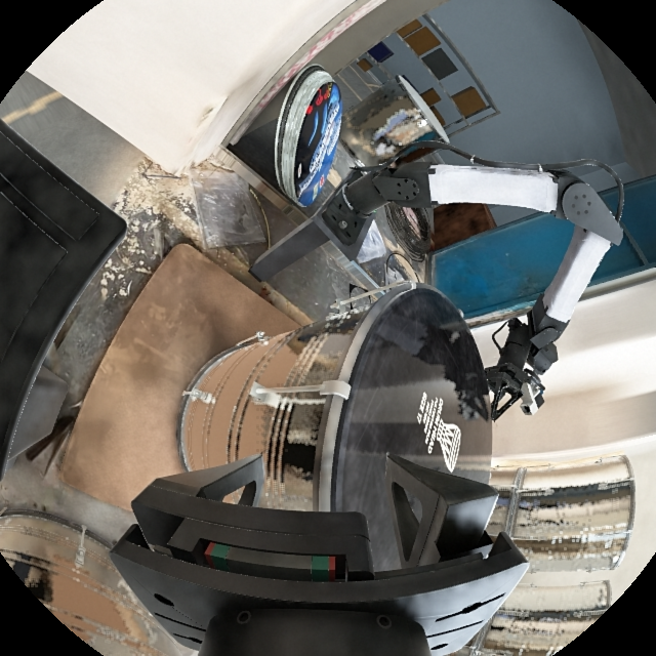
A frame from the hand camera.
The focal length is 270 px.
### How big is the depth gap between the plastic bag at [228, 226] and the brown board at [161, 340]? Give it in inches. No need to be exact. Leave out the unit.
7

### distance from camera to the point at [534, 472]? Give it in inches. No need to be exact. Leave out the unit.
28

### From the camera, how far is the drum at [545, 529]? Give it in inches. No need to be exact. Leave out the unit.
19

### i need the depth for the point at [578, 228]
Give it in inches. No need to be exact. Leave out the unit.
11

